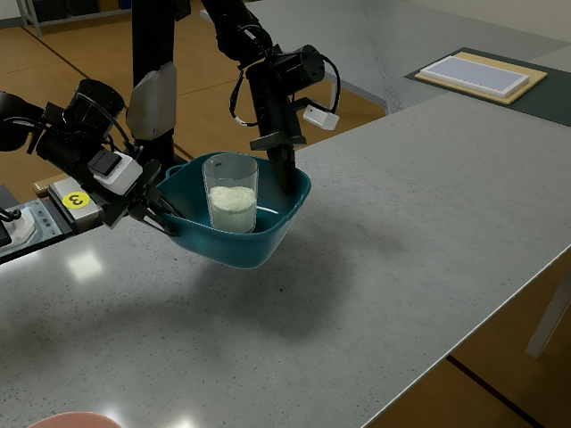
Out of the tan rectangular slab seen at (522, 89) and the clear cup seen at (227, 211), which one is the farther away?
The tan rectangular slab is the farther one.
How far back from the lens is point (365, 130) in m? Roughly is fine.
Its depth is about 1.18 meters.
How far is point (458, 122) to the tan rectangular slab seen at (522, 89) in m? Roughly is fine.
I'd say 0.32 meters.
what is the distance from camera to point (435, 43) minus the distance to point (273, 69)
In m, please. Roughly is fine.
Just about 1.09 meters.
